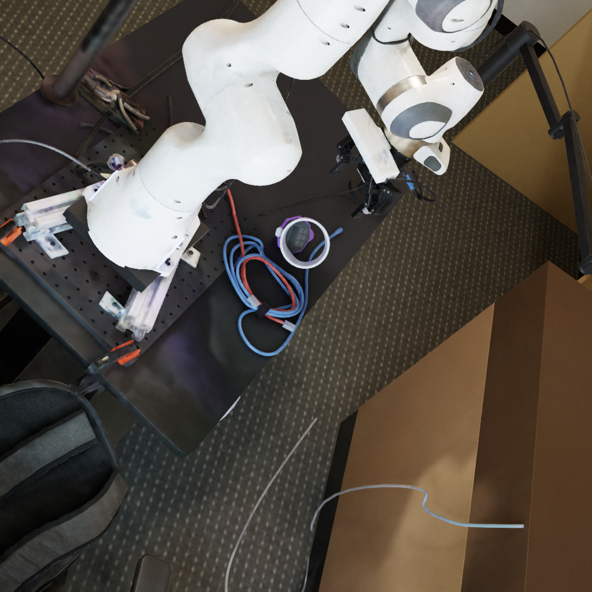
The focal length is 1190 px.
camera to the surface at 506,440 distance pls
Answer:
2.26 m.
How do the grey strap at 69,532 and the toy at 295,228 compare, which is closer to the camera?
Answer:
The grey strap.
The surface at 453,501 is how far from the surface at 293,187?
Answer:
0.68 m.
In this photo, does the surface at 293,187 lie less than 0.96 m from the point the shot was taken from? True or false?
Answer:
False.
Along the viewing direction, how far away is the surface at 206,248?
Answer:
2.04 m.
What's the distance to the surface at 407,342 from the camera position?
Answer:
3.35 m.
